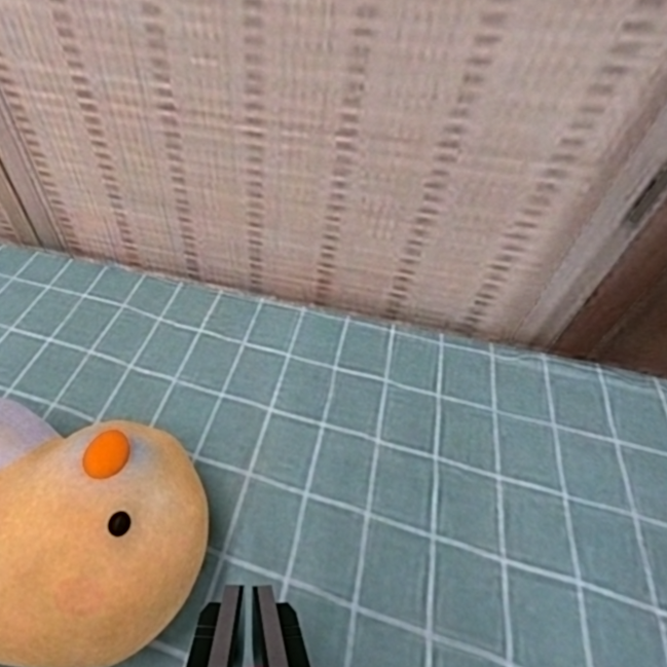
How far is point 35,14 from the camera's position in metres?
0.220

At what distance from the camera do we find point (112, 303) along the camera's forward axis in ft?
1.160

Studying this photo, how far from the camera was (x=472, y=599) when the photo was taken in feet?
0.920

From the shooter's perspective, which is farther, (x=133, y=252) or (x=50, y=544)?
(x=133, y=252)

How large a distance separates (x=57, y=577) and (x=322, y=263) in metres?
0.270

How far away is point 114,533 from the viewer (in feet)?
0.605

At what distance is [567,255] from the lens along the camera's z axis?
322 mm

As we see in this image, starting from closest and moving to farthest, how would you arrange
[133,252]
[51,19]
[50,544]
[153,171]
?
[50,544], [51,19], [153,171], [133,252]

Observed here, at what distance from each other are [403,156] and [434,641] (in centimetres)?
27.4

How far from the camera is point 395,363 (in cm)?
36.1

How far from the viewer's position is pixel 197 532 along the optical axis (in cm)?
21.8

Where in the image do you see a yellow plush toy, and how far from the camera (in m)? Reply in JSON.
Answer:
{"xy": [11, 587], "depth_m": 0.174}

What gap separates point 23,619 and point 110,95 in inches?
11.71

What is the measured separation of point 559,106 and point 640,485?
24.5cm

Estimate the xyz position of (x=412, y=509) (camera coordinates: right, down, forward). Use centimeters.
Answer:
(4.3, 10.4, 30.1)

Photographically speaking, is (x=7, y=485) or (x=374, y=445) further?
(x=374, y=445)

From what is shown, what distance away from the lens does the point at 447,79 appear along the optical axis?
24.0 cm

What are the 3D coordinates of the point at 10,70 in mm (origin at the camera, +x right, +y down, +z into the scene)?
(-233, -189, 250)
